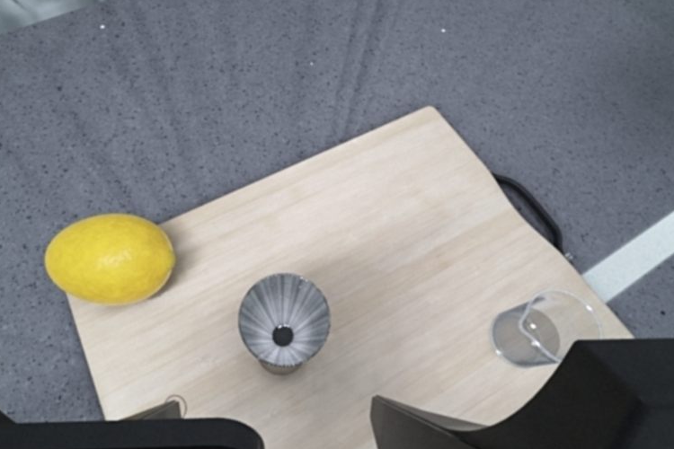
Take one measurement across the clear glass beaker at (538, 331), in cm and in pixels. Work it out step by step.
True size ~ 7.0 cm
Endpoints: (498, 354), (588, 305)
Size in the image = sqrt((588 - 498)**2 + (354 - 305)**2) = 102 px
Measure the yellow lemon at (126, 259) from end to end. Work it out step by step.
True size ~ 8.7 cm
Endpoints: (45, 259), (175, 259)
Size in the image = 175 - 45 = 130 px
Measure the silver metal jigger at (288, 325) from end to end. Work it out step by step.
True size ~ 4.6 cm
Endpoints: (254, 283), (314, 356)
Size in the image = sqrt((314 - 254)**2 + (356 - 283)**2) = 94 px
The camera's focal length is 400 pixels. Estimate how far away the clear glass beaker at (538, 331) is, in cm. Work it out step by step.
Depth = focal length * true size / size in the image = 400 * 7.0 / 102 = 27.5 cm
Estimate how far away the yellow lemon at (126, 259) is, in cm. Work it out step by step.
Depth = focal length * true size / size in the image = 400 * 8.7 / 130 = 26.8 cm
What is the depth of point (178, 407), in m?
0.147
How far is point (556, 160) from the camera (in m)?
0.409
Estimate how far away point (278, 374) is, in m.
0.287
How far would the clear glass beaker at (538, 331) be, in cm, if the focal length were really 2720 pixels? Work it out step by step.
Depth = focal length * true size / size in the image = 2720 * 7.0 / 102 = 186.7 cm
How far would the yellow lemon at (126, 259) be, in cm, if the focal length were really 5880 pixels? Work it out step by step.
Depth = focal length * true size / size in the image = 5880 * 8.7 / 130 = 393.5 cm
